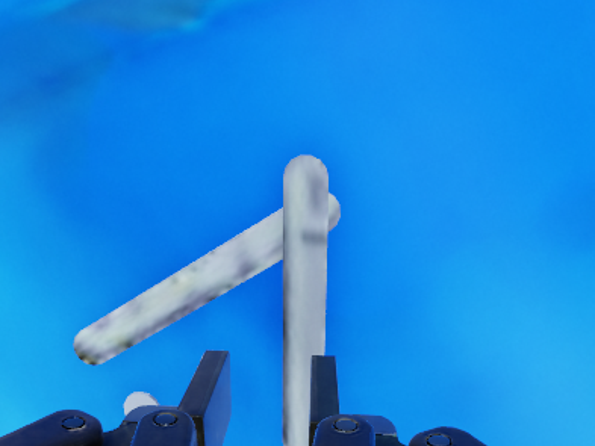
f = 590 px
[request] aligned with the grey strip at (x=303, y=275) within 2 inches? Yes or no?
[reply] yes
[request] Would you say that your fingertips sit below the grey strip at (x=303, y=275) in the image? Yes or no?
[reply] Yes.
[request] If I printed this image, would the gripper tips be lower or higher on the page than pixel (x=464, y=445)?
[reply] The gripper tips are higher in the image.
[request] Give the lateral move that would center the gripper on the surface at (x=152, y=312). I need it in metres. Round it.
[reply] Just about 0.04 metres left.
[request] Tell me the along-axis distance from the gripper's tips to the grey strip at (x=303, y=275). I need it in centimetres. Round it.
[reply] About 2 centimetres, forward only.
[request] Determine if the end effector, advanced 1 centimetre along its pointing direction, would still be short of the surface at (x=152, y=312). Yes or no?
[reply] yes
